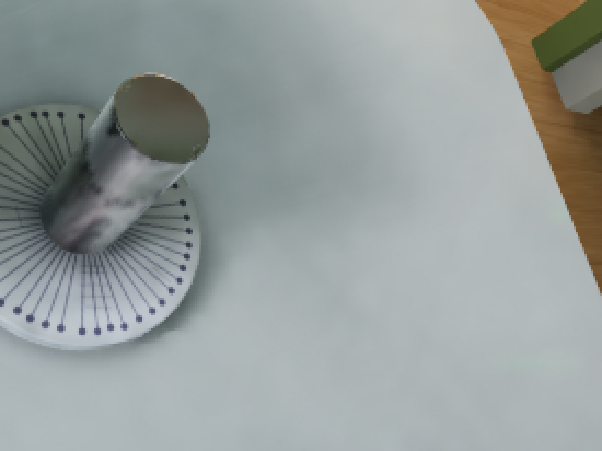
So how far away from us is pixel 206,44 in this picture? I'd say 35.1 centimetres.
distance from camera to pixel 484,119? That's 47.0 centimetres.
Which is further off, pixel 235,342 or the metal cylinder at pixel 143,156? Pixel 235,342 is further away.
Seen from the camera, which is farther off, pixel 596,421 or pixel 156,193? Pixel 596,421, I'd say.
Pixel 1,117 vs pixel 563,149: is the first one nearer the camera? yes
